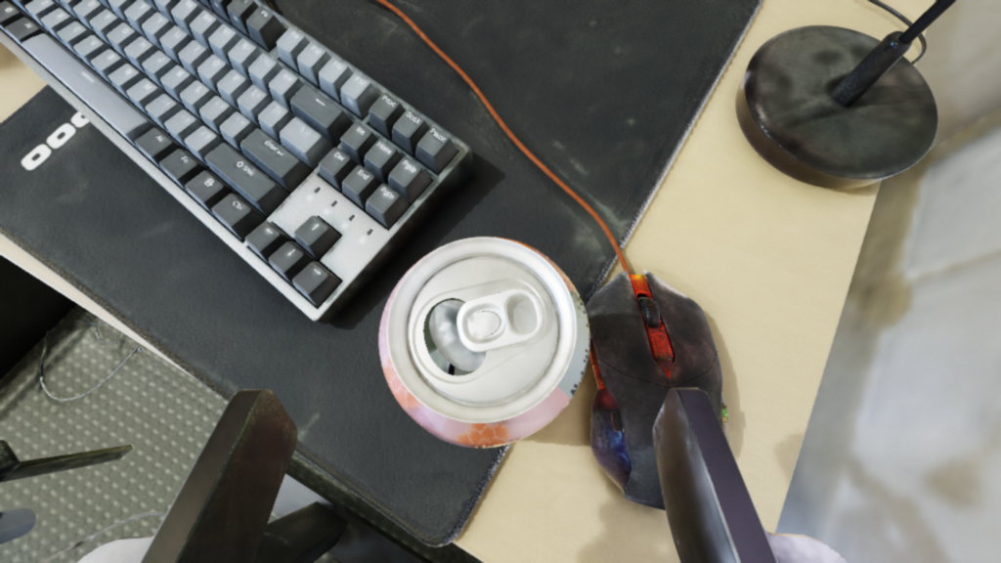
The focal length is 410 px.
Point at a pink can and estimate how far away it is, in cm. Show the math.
Pixel: (519, 323)
Edges: (409, 416), (559, 266)
Size in pixels = √((559 - 409)² + (416 - 266)²) = 212 px
Actual size ≈ 6.1 cm
Distance from the camera = focal length × actual size / size in pixels = 410 × 6.1 / 212 = 11.8 cm
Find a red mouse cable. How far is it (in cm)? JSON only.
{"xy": [527, 152], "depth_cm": 26.6}
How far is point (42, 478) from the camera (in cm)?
91.8
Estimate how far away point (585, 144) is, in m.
0.28
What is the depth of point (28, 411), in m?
0.96
